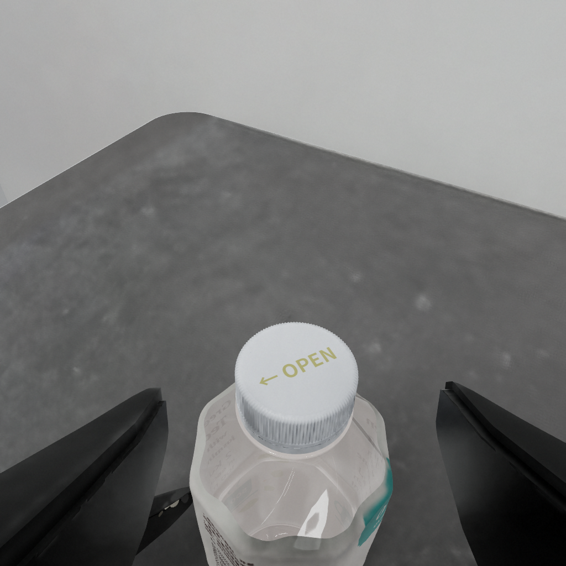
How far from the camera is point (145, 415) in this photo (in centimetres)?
7.4

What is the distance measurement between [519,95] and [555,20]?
6.7cm

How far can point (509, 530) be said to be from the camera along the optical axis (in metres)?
0.060

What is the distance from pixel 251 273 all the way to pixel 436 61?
0.282 m

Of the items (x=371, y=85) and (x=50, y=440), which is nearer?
(x=50, y=440)

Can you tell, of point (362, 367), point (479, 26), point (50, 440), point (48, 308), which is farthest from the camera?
point (479, 26)

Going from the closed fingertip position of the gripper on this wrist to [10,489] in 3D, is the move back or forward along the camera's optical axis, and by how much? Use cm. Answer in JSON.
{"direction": "back", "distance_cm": 3.5}

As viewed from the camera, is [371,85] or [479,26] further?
[371,85]

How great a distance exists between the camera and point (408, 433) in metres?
0.333

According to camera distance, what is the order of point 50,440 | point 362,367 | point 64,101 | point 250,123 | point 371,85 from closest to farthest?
point 50,440, point 362,367, point 371,85, point 250,123, point 64,101

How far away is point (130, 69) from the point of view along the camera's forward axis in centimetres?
69.7

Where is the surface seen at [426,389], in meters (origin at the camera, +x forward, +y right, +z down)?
(0.358, 0.105, 0.079)

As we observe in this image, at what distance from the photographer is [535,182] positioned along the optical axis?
1.660 feet

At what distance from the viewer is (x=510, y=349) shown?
0.386 m

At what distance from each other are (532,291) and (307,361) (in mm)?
382

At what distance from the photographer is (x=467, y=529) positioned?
0.071 meters

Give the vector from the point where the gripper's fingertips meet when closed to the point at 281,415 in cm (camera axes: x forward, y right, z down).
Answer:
(2.2, -0.2, 0.5)

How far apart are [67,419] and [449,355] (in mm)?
285

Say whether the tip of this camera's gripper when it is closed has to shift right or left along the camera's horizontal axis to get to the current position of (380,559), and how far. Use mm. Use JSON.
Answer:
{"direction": "right", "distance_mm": 53}

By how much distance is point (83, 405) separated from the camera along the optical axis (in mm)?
345

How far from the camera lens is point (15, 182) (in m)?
1.064

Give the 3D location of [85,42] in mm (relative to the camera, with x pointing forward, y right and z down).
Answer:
(708, -287, -350)

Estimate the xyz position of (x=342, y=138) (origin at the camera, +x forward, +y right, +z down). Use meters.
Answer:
(0.590, 0.072, -0.175)

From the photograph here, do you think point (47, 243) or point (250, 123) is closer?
point (47, 243)

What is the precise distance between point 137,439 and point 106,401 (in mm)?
306

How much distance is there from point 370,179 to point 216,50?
25.4cm

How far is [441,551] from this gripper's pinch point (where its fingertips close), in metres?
0.252
